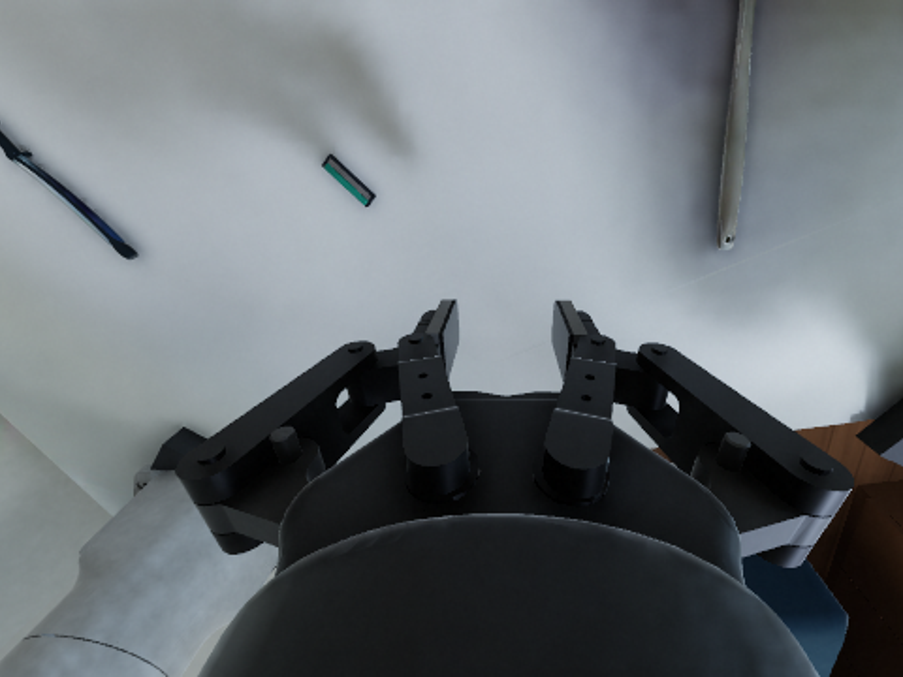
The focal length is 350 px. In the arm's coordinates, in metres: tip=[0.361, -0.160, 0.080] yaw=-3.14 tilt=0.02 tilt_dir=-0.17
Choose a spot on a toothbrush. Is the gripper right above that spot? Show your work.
Toothbrush: at (736, 115)
Going straight down, the gripper lands at: (508, 255)
Offset right in the picture ≈ 0.139 m
Offset up in the picture ≈ 0.089 m
Picture right, in the arm's axes = (cos(yaw), sin(yaw)) = (cos(-3.14), sin(-3.14)) = (-1.000, -0.002)
Picture up, in the arm's axes = (-sin(yaw), cos(yaw)) = (0.002, -1.000)
Move = offset right × picture right + offset up × picture up = 0.139 × (-1.000, -0.002) + 0.089 × (0.002, -1.000) = (-0.139, -0.089) m
Goal = tip + move = (0.361, -0.160) + (-0.139, -0.089) = (0.222, -0.249) m
Distance to move = √((-0.139)² + (-0.089)²) = 0.165 m
Lined up (within 0.02 m)? 0.165 ≥ 0.02, so no
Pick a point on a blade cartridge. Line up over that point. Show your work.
Blade cartridge: at (337, 172)
Going straight down, the gripper lands at: (508, 255)
Offset right in the picture ≈ -0.119 m
Offset up in the picture ≈ 0.059 m
Picture right, in the arm's axes = (cos(yaw), sin(yaw)) = (cos(-3.14), sin(-3.14)) = (-1.000, -0.002)
Picture up, in the arm's axes = (-sin(yaw), cos(yaw)) = (0.002, -1.000)
Move = offset right × picture right + offset up × picture up = -0.119 × (-1.000, -0.002) + 0.059 × (0.002, -1.000) = (0.119, -0.059) m
Goal = tip + move = (0.361, -0.160) + (0.119, -0.059) = (0.480, -0.219) m
Distance to move = √(0.119² + (-0.059)²) = 0.133 m
Lined up before the move (within 0.02 m)? 0.133 ≥ 0.02, so no
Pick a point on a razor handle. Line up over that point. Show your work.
Razor handle: at (85, 211)
Going straight down, the gripper lands at: (508, 255)
Offset right in the picture ≈ -0.314 m
Offset up in the picture ≈ 0.035 m
Picture right, in the arm's axes = (cos(yaw), sin(yaw)) = (cos(-3.14), sin(-3.14)) = (-1.000, -0.002)
Picture up, in the arm's axes = (-sin(yaw), cos(yaw)) = (0.002, -1.000)
Move = offset right × picture right + offset up × picture up = -0.314 × (-1.000, -0.002) + 0.035 × (0.002, -1.000) = (0.314, -0.034) m
Goal = tip + move = (0.361, -0.160) + (0.314, -0.034) = (0.675, -0.194) m
Distance to move = √(0.314² + (-0.034)²) = 0.316 m
Lined up before the move (within 0.02 m)? 0.316 ≥ 0.02, so no
